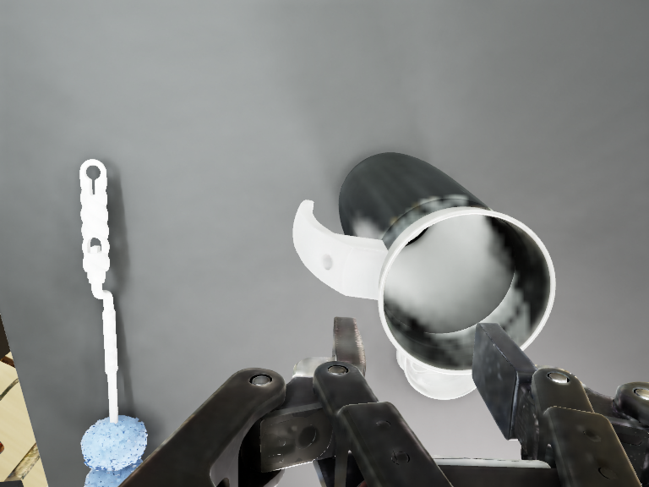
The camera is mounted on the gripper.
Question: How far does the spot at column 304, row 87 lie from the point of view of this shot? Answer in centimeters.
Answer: 41.0 cm

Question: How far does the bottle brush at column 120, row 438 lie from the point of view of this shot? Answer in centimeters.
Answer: 45.0 cm

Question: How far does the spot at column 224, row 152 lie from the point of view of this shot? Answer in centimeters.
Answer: 42.3 cm

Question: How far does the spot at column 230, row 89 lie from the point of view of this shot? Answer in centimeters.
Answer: 40.8 cm

